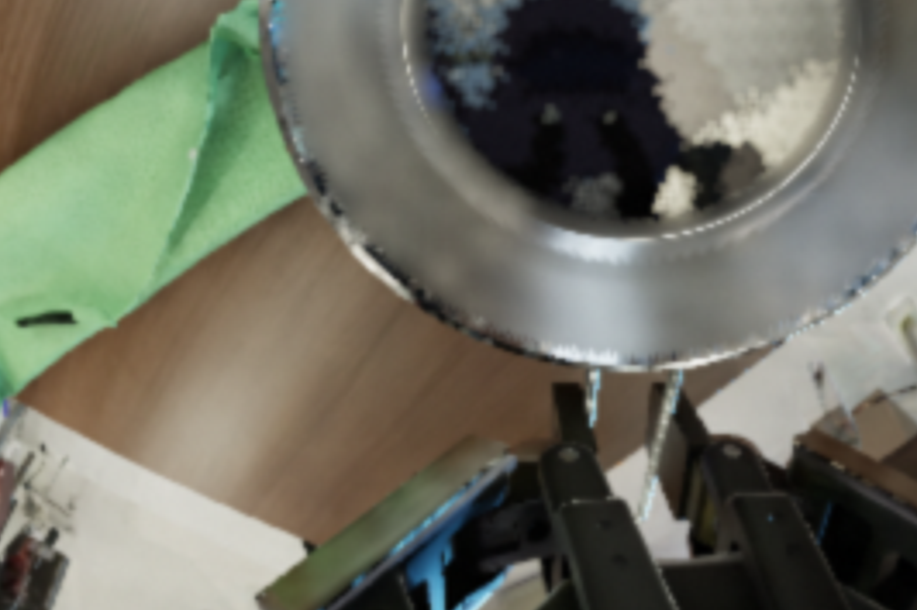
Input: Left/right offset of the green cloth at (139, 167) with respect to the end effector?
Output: 0.165 meters to the left
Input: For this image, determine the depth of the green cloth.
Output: about 0.197 meters
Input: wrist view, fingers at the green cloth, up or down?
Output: up
